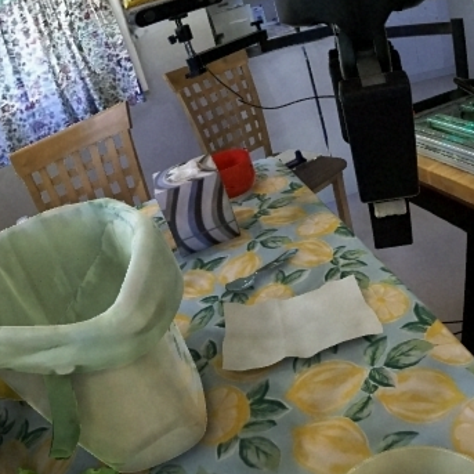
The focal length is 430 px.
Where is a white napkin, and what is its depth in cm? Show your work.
Pixel: (306, 314)
Edges: (223, 339), (370, 307)
Size in the image = √((370 - 223)² + (339 - 307)²) = 150 px
True size ≈ 18.7 cm
Distance from the camera = focal length · true size / size in the image = 430 · 18.7 / 150 = 53.6 cm
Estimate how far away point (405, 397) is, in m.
0.422
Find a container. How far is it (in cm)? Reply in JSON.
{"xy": [133, 308], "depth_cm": 29.7}
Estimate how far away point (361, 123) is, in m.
0.159
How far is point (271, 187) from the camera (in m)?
0.904
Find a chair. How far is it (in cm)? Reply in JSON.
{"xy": [73, 144], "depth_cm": 120.2}
